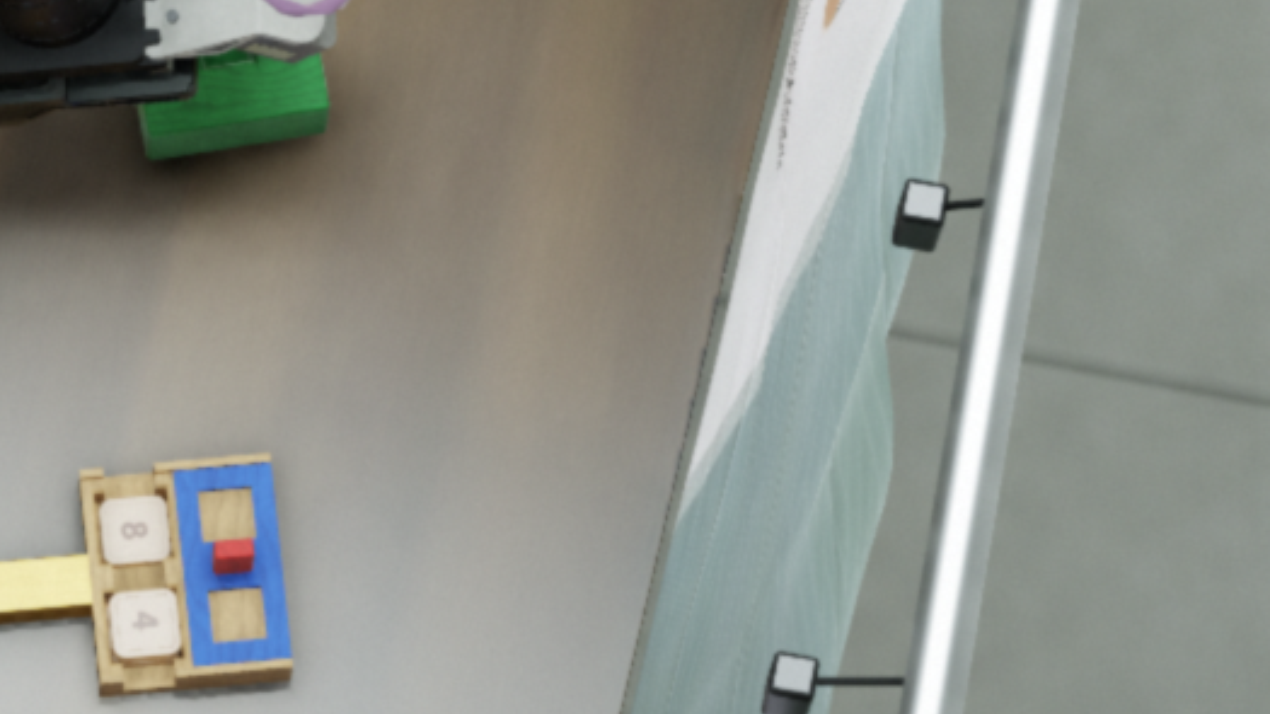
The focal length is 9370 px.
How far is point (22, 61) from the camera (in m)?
3.703
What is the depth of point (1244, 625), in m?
4.582
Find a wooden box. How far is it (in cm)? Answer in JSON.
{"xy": [216, 540], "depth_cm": 377.7}
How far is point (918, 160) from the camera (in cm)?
296.8
